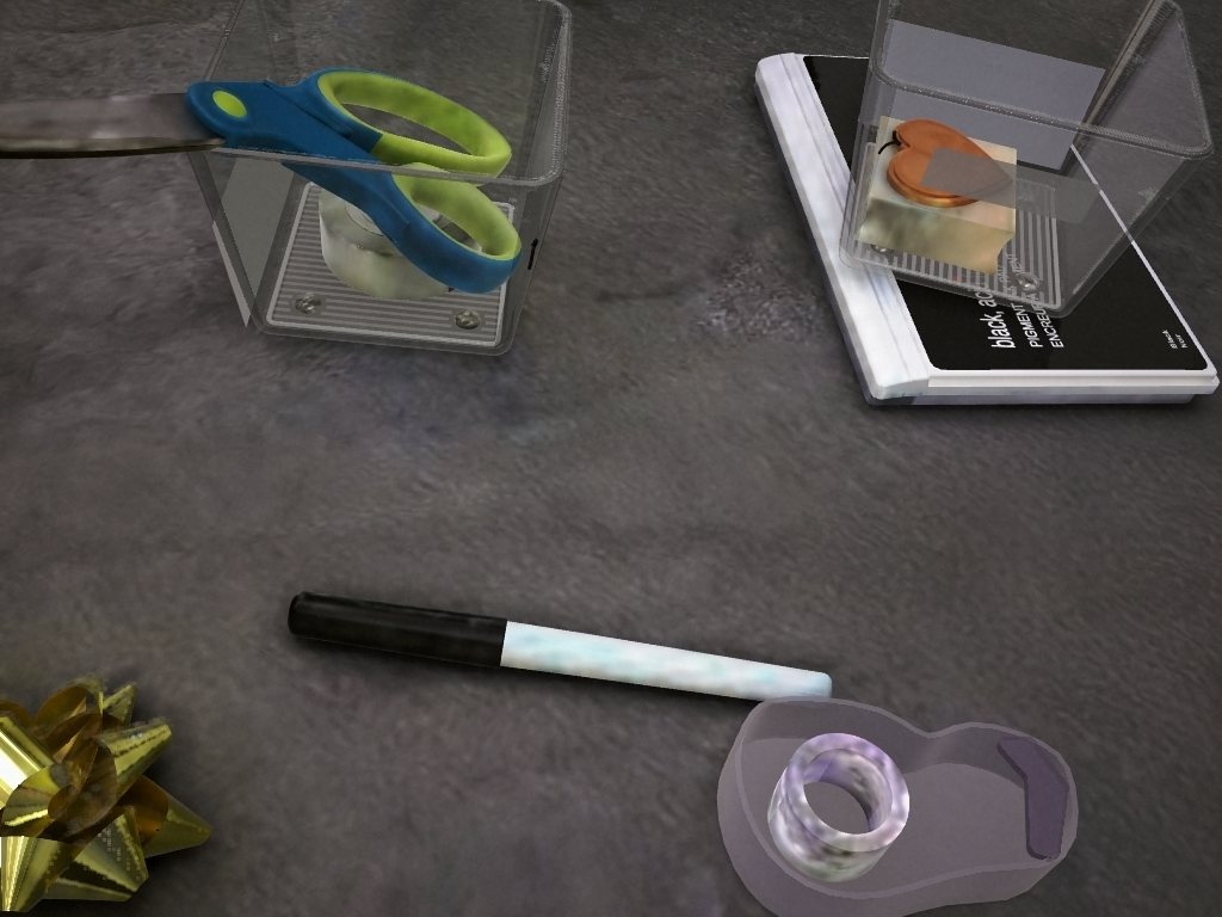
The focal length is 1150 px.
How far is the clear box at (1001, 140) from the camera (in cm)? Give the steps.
True size ≈ 9.7 cm
Endpoints: (858, 118), (1193, 171)
Size in pixels = sqrt((1193 - 858)^2 + (171 - 118)^2) = 339 px
Distance = focal length * true size / size in pixels = 1150 * 9.7 / 339 = 32.9 cm
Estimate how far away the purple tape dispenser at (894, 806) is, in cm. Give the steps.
True size ≈ 8.4 cm
Endpoints: (717, 806), (1077, 806)
Size in pixels = 1077 - 717 = 360 px
Distance = focal length * true size / size in pixels = 1150 * 8.4 / 360 = 26.8 cm
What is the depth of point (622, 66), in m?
0.496
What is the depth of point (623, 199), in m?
0.434
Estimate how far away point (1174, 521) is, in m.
0.361
